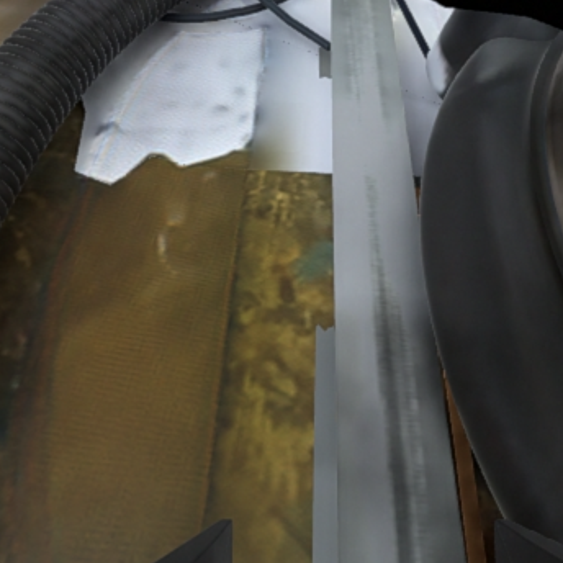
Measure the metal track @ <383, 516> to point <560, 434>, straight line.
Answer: 5.2 centimeters
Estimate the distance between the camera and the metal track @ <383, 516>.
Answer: 12.1 centimeters
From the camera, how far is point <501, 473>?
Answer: 11.2 centimeters
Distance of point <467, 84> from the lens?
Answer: 15.2 centimeters
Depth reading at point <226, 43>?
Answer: 25.6 centimeters
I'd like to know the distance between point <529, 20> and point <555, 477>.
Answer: 18.0 centimeters
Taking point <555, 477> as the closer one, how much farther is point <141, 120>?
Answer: 12.7 centimeters
